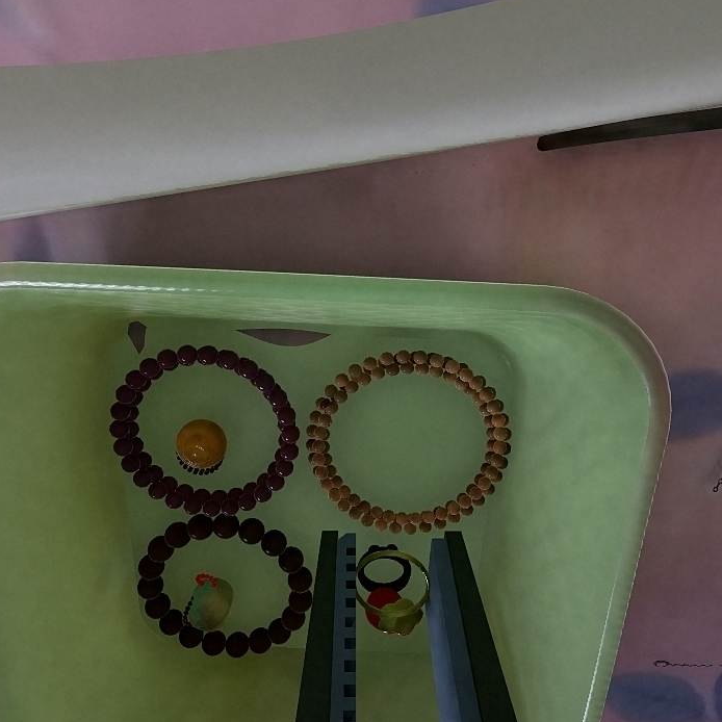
> Determine the distance from the dark maroon bead bracelet seen at (158, 490) to the light tan bead strand seen at (314, 457). In centimeters, please. Use a full sentence.
A string stretched from the dark maroon bead bracelet seen at (158, 490) to the light tan bead strand seen at (314, 457) would measure 5.2 cm.
> Determine the distance from the surface at (120, 675) to the dark brown bead bracelet seen at (229, 530). In centimeters, please. Use a full sentence.
A string stretched from the surface at (120, 675) to the dark brown bead bracelet seen at (229, 530) would measure 7.3 cm.
> Determine the distance from the surface at (10, 667) to the surface at (438, 490). In centimeters, please. Use a full sentence.
A string stretched from the surface at (10, 667) to the surface at (438, 490) would measure 14.0 cm.
> Determine the distance from the surface at (276, 666) to the surface at (389, 323). In centimeters, please. Use a full sentence.
A string stretched from the surface at (276, 666) to the surface at (389, 323) would measure 14.3 cm.
> Determine the distance from the surface at (591, 669) to the surface at (462, 407). In centimeters, please. Use a full sentence.
A string stretched from the surface at (591, 669) to the surface at (462, 407) would measure 8.0 cm.
> Could you estimate how far the light tan bead strand seen at (314, 457) is from the camera, in centimeters? Use a full sentence.
The depth of the light tan bead strand seen at (314, 457) is 16.5 cm.
> Of the two, the surface at (276, 666) and the dark maroon bead bracelet seen at (158, 490), which one is farther back? Use a full sentence.
Of the pair the surface at (276, 666) and the dark maroon bead bracelet seen at (158, 490), the one farther out is the surface at (276, 666).
> depth from camera for the surface at (591, 669)
In centimeters, please. Use a full sentence.
The camera sees the surface at (591, 669) at a depth of 13.9 cm.
